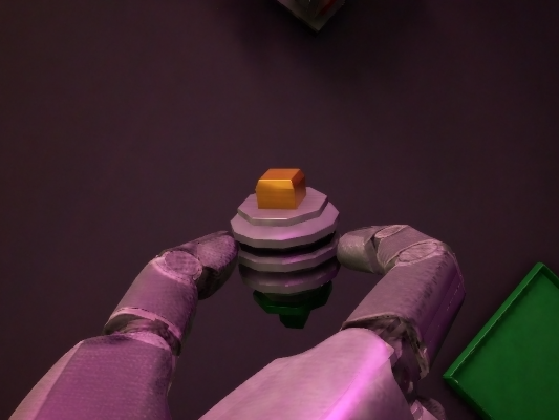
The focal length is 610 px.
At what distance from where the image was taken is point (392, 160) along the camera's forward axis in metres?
0.416

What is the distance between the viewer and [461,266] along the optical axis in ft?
1.314

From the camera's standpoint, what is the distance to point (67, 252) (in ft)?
1.212

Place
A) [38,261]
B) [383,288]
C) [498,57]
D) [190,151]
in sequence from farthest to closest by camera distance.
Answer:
[498,57], [190,151], [38,261], [383,288]

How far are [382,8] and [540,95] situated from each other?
13.4 centimetres

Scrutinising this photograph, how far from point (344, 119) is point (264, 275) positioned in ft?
0.756

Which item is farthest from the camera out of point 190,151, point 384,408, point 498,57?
point 498,57

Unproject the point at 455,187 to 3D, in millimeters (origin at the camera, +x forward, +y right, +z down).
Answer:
(416, 122, -16)

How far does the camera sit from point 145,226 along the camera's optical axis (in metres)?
0.380

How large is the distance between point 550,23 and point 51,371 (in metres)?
0.452

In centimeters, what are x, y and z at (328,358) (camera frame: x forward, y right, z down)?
(12.3, 1.0, 3.0)

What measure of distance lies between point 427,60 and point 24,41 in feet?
0.911

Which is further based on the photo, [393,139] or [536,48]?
[536,48]

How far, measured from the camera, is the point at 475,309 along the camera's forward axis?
393 millimetres

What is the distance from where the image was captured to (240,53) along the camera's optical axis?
42.3 centimetres

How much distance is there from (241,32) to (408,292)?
12.71 inches

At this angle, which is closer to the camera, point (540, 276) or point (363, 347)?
point (363, 347)

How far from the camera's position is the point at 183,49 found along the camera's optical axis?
41.8cm

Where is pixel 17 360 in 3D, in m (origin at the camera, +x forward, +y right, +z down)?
(0.349, -0.148, 0.085)

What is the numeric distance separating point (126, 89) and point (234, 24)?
89 millimetres

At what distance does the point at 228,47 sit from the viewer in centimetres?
42.3

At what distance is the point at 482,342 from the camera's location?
0.383 metres

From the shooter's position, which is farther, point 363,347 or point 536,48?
point 536,48
